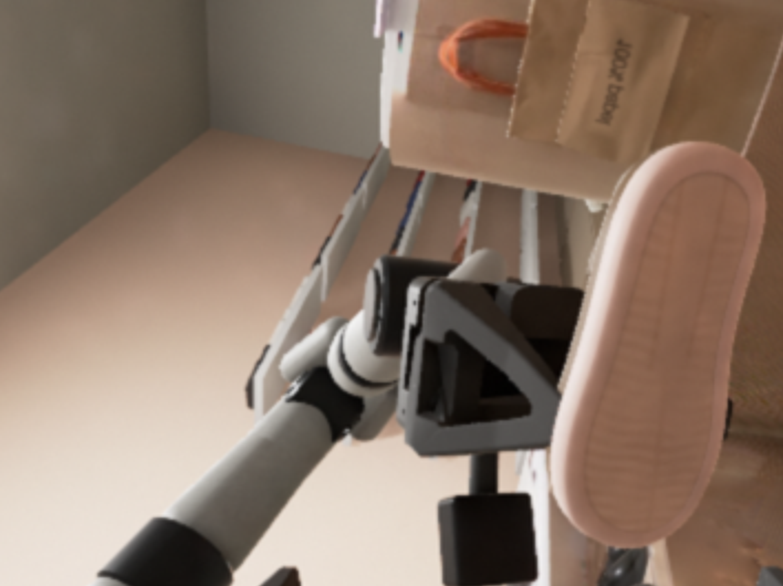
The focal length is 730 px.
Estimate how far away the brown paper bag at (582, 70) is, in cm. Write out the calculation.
Actual span ≈ 29.8 cm
Endpoints: (447, 37), (667, 91)
Span in the image = √((667 − 447)² + (91 − 37)²) = 227 px
Distance from the camera = focal length × actual span / span in the image = 730 × 29.8 / 227 = 95.8 cm
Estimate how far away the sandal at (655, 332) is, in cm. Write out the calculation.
Actual span ≈ 12.9 cm
Endpoints: (614, 545), (692, 141)
Span in the image = √((692 − 614)² + (545 − 141)²) = 411 px
Distance from the camera = focal length × actual span / span in the image = 730 × 12.9 / 411 = 22.9 cm
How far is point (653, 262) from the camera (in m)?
0.207
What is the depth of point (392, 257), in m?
0.446
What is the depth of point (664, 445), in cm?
23.7
